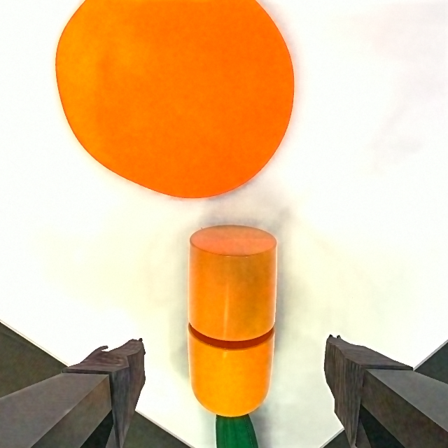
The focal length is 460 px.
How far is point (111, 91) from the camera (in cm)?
17.4
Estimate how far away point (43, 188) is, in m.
0.194
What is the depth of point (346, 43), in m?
0.179
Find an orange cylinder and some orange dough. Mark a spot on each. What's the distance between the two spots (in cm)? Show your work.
Orange cylinder: at (241, 285), depth ≈ 17.2 cm
Orange dough: at (204, 106), depth ≈ 17.7 cm
Difference across the image ≈ 6.9 cm
Depth difference = 17.7 - 17.2 = 0.5 cm
Straight-line distance = √(difference across the image² + depth difference²) = √(6.9² + 0.5²) = 6.9 cm
